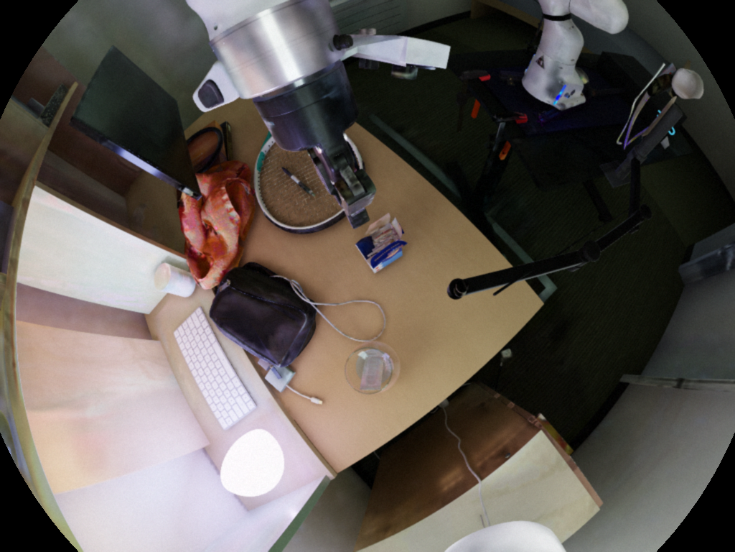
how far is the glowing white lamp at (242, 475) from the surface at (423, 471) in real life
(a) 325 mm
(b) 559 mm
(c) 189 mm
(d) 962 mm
b

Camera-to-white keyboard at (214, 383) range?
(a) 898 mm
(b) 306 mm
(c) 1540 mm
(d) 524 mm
d

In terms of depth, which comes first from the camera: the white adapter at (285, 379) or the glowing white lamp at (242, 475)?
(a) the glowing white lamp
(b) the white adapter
a

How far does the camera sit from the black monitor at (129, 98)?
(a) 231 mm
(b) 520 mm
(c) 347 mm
c

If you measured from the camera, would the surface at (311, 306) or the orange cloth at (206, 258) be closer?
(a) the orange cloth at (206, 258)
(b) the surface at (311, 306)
b

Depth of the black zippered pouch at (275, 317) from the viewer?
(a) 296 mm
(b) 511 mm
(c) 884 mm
b

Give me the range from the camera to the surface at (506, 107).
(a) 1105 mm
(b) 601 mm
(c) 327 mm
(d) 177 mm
b

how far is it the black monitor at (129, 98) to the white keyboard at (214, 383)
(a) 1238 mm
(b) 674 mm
b

